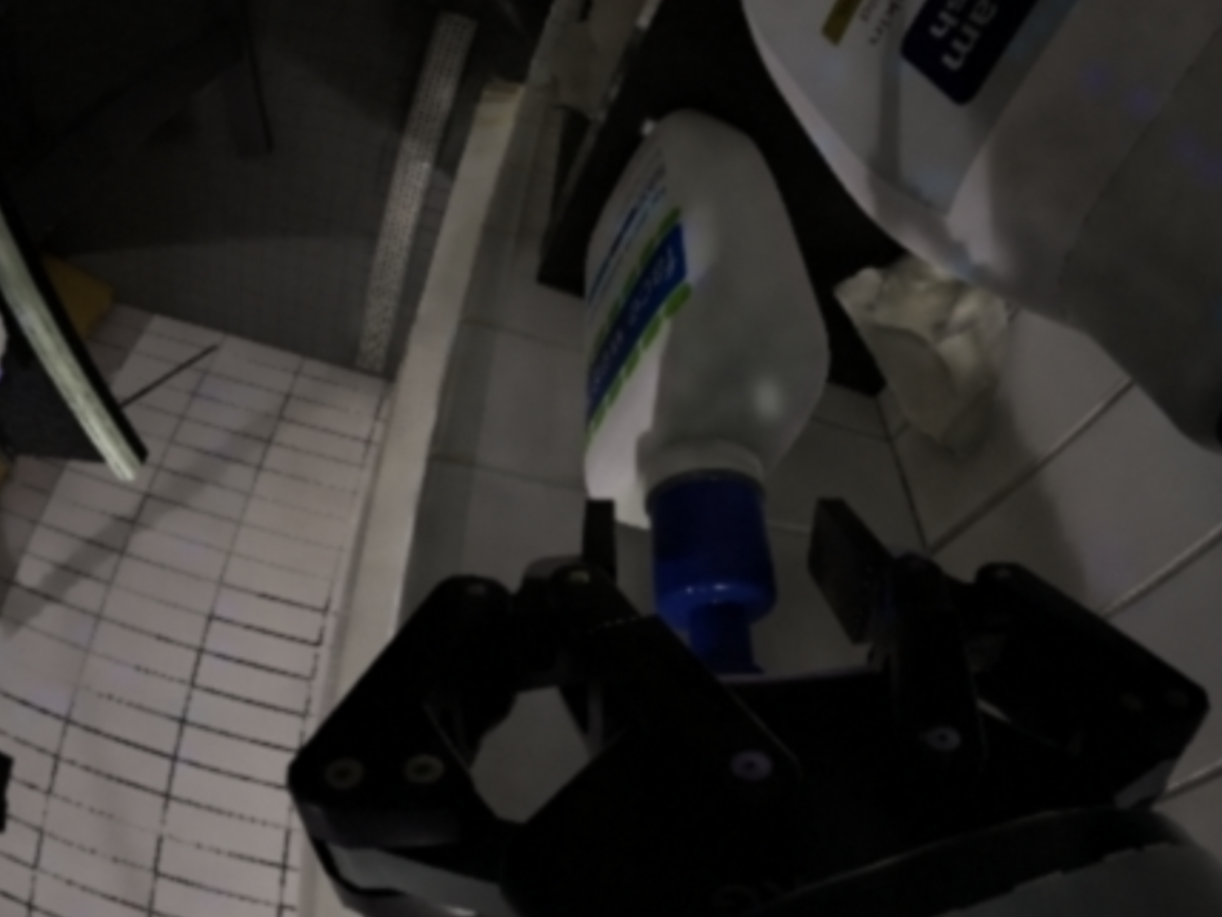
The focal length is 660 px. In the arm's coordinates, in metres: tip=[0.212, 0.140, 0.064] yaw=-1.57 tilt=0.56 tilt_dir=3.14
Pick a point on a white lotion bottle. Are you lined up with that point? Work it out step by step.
White lotion bottle: pixel (658, 352)
Spot straight below the gripper: (709, 514)
Offset right in the picture ≈ -0.014 m
Offset up in the picture ≈ 0.031 m
Picture right, in the arm's axes = (cos(yaw), sin(yaw)) = (cos(-1.57), sin(-1.57)) = (0.001, -1.000)
Picture up, in the arm's axes = (-sin(yaw), cos(yaw)) = (1.000, 0.001)
Move = offset right × picture right + offset up × picture up = -0.014 × (0.001, -1.000) + 0.031 × (1.000, 0.001) = (0.031, 0.014) m
New position = tip + move = (0.212, 0.140) + (0.031, 0.014) = (0.243, 0.154) m
Length of the move = √(0.031² + 0.014²) = 0.034 m
Lined up (within 0.02 m)? 0.034 ≥ 0.02, so no
